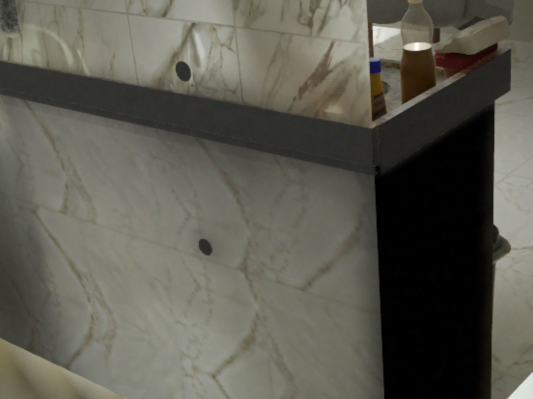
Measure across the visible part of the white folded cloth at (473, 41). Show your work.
True size ≈ 5.5 cm
Opposite edges: (466, 28), (478, 51)
Size in the image = √((478 - 466)² + (51 - 28)²) = 26 px
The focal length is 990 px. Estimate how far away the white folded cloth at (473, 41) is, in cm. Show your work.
Distance = focal length · true size / size in the image = 990 · 5.5 / 26 = 209.4 cm
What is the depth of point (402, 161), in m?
1.905
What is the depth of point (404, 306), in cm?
204.0
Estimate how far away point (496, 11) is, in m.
2.256
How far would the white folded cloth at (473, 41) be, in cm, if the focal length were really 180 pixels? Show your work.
Distance = focal length · true size / size in the image = 180 · 5.5 / 26 = 38.1 cm
